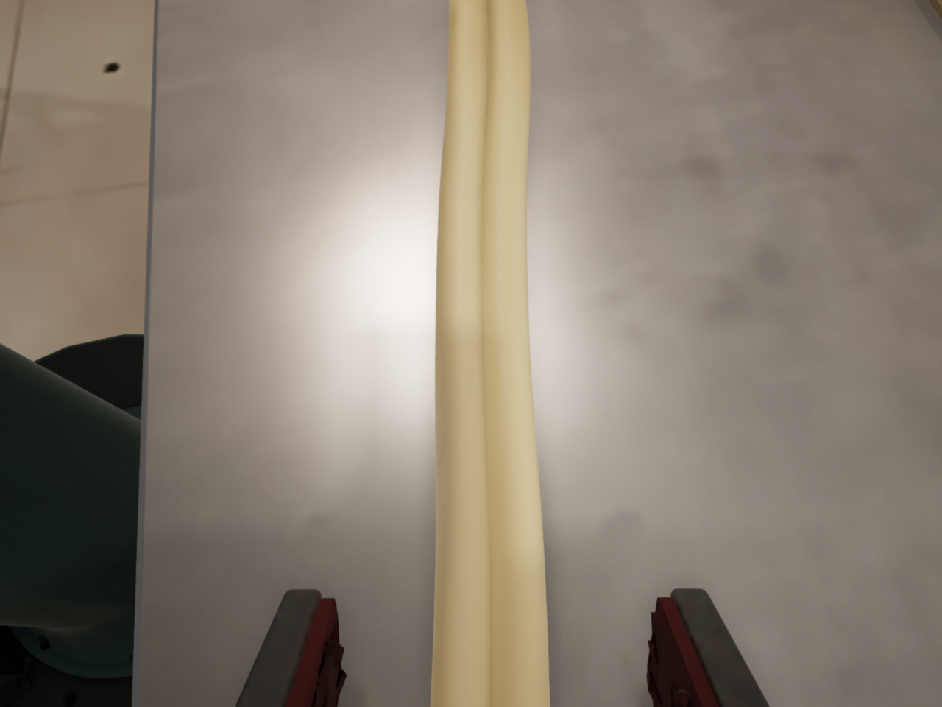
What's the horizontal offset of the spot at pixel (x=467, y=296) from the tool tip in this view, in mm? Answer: Left: 4 millimetres.
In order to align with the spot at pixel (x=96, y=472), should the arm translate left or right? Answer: Left.
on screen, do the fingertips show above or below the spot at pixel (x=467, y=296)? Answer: Below.
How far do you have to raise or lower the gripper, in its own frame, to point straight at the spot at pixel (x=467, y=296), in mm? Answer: Up: 40 millimetres.
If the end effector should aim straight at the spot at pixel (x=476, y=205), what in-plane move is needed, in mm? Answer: Left: 2 millimetres, then up: 57 millimetres.
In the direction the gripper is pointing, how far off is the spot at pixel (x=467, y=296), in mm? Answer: 51 millimetres.
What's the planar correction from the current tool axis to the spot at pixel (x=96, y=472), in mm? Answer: Left: 242 millimetres, then down: 134 millimetres.
